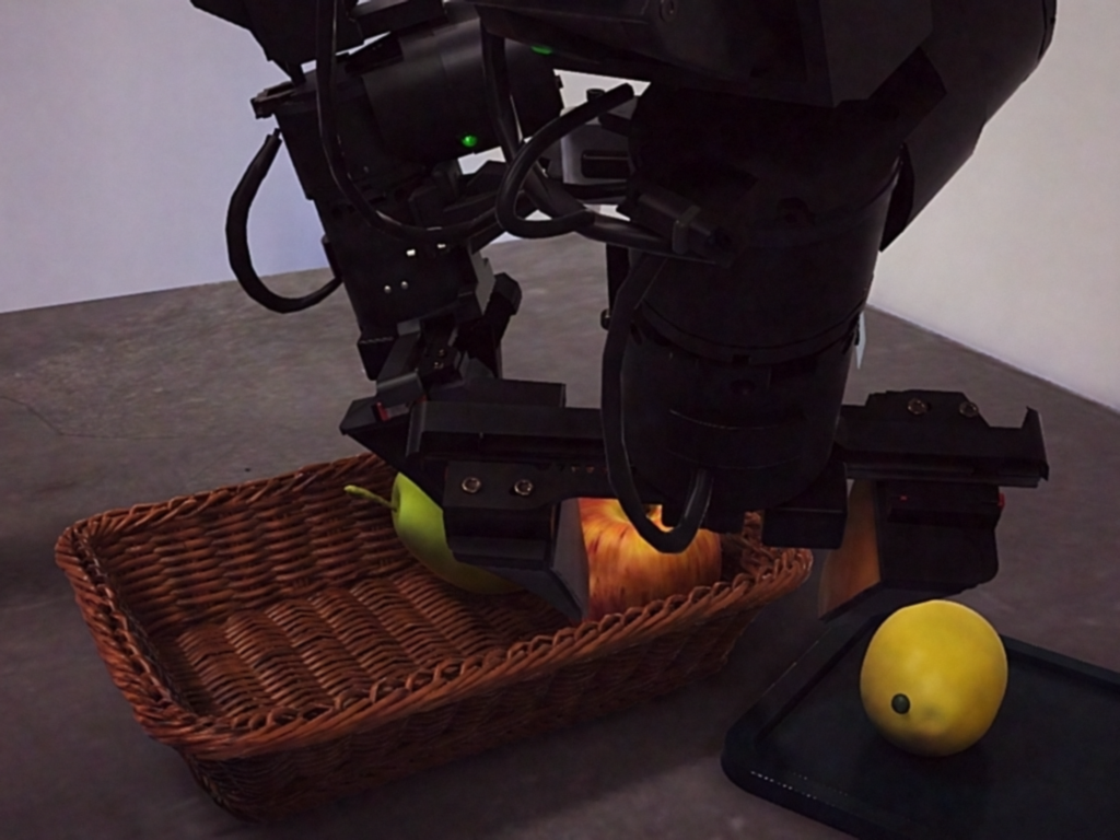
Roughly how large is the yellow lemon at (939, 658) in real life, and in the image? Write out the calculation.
Physical size ≈ 6.4 cm
Endpoints: (909, 752), (958, 603)
Size in pixels = √((958 - 909)² + (752 - 603)²) = 157 px
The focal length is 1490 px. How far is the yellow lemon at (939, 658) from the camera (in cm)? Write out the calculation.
Depth = focal length × physical size / size in pixels = 1490 × 6.4 / 157 = 60.7 cm
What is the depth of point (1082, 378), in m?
0.983
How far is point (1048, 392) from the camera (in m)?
0.987
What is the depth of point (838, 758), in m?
0.600
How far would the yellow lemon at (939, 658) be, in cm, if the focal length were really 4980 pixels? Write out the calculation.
Depth = focal length × physical size / size in pixels = 4980 × 6.4 / 157 = 203.0 cm
